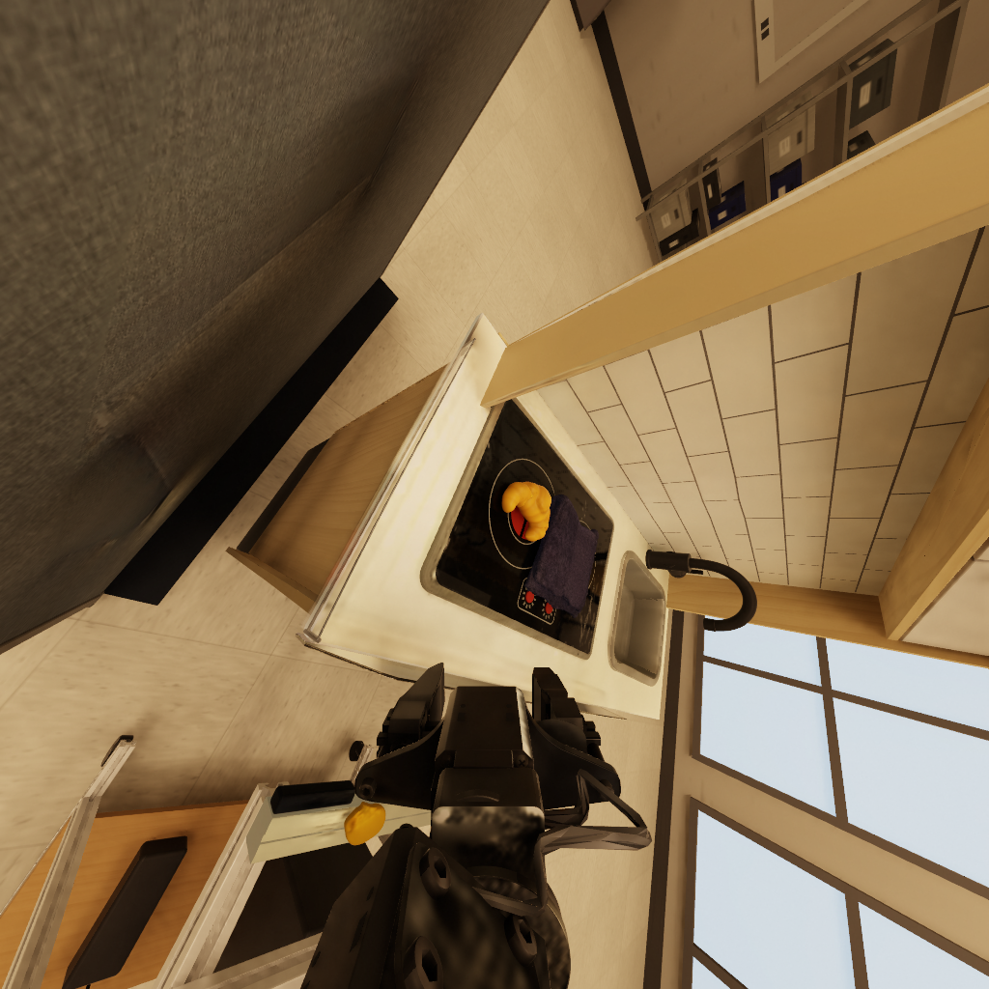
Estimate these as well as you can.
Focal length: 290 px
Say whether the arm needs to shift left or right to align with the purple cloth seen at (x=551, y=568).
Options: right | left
right
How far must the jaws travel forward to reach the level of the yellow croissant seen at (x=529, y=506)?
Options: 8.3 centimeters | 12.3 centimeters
8.3 centimeters
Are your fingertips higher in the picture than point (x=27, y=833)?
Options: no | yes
yes
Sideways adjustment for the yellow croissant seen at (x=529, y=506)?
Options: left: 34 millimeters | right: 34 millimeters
right: 34 millimeters
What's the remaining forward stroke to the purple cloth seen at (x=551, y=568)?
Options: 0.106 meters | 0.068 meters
0.106 meters
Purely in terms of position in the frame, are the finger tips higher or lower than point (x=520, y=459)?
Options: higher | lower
lower
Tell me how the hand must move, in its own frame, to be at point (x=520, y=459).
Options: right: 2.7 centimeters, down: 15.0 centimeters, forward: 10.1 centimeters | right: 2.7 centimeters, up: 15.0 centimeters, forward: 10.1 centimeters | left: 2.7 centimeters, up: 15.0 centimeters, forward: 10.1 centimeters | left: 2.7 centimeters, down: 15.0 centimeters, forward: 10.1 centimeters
right: 2.7 centimeters, up: 15.0 centimeters, forward: 10.1 centimeters
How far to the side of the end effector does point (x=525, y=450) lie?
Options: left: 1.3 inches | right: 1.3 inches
right: 1.3 inches
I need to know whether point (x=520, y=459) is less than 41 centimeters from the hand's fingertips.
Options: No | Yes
Yes
